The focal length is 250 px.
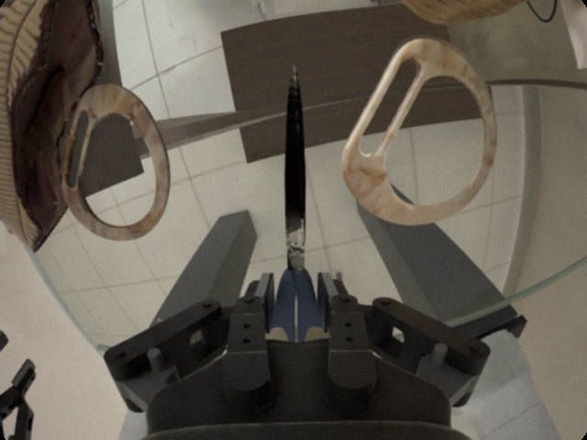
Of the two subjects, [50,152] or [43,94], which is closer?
[43,94]

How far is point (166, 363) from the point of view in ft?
0.23

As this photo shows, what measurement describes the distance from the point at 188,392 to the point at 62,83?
0.913ft

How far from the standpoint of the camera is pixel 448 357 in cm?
6.5

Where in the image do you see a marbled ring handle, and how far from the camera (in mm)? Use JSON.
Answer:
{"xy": [379, 194], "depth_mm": 194}

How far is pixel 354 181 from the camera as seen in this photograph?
19.1 centimetres

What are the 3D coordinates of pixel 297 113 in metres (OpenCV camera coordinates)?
(0.002, -0.049, 0.109)

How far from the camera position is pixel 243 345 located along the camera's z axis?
0.224ft

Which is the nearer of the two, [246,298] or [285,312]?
[246,298]

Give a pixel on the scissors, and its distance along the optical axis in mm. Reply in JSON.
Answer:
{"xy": [288, 285], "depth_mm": 149}

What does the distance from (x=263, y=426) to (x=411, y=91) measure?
8.22 inches

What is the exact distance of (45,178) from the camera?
183 mm

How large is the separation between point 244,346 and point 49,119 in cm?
29.5

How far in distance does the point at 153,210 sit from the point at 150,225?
0.70 inches

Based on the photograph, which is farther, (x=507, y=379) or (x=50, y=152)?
(x=507, y=379)

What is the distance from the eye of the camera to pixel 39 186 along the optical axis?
0.608 ft

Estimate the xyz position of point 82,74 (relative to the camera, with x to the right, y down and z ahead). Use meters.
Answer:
(-0.196, -0.134, 0.143)

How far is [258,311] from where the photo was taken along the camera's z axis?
100 millimetres

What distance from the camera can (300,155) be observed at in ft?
0.39
